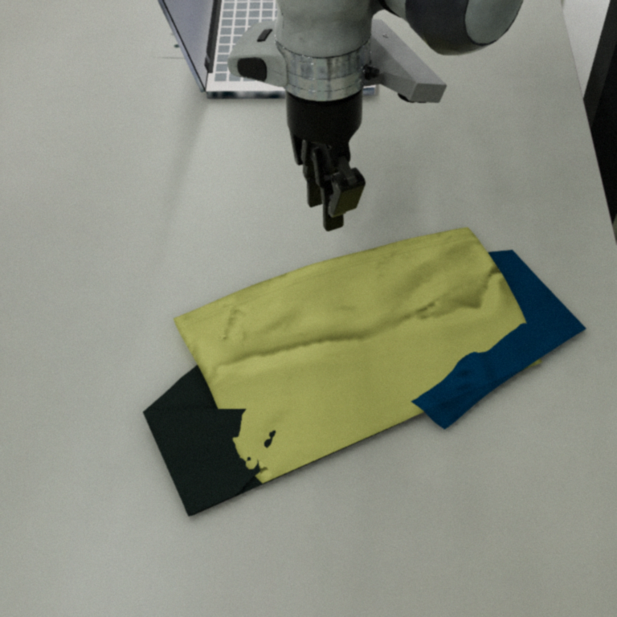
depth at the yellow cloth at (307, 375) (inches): 36.0
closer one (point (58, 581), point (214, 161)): point (58, 581)
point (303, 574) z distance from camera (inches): 31.1
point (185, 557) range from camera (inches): 31.5
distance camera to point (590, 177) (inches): 45.0
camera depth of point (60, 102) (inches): 49.6
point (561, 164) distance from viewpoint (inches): 45.7
